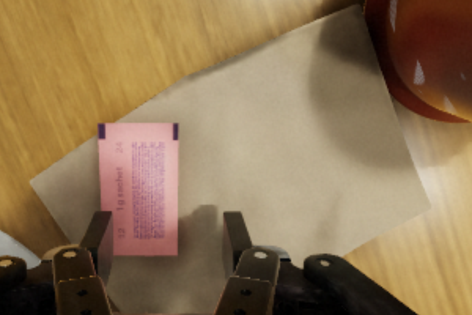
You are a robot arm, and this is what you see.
Is the separation between the pink rectangle and the tool tip below 8 centimeters? Write 1 for yes and 0 for no.
1

